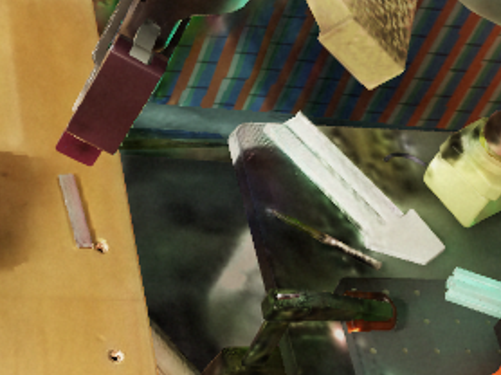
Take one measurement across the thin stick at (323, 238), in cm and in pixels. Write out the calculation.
Real size ≈ 9.2 cm
Edges: (272, 211), (379, 267)
Size in pixels = √((379 - 272)² + (267 - 211)²) = 121 px
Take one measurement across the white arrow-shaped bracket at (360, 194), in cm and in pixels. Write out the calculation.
Real size ≈ 15.9 cm
Edges: (294, 117), (419, 263)
Size in pixels = √((419 - 294)² + (263 - 117)²) = 192 px
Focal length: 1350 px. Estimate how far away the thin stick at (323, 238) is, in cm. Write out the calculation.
Distance from the camera = focal length · real size / size in pixels = 1350 · 9.2 / 121 = 102.6 cm
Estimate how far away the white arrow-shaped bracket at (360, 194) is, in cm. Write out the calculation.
Distance from the camera = focal length · real size / size in pixels = 1350 · 15.9 / 192 = 111.8 cm
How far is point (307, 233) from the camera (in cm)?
103.8
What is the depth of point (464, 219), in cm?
107.7
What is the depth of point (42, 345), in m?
0.81
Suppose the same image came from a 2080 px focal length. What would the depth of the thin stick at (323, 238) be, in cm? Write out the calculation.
Distance from the camera = focal length · real size / size in pixels = 2080 · 9.2 / 121 = 158.1 cm
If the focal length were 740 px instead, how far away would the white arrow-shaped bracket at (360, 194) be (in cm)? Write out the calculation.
Distance from the camera = focal length · real size / size in pixels = 740 · 15.9 / 192 = 61.3 cm
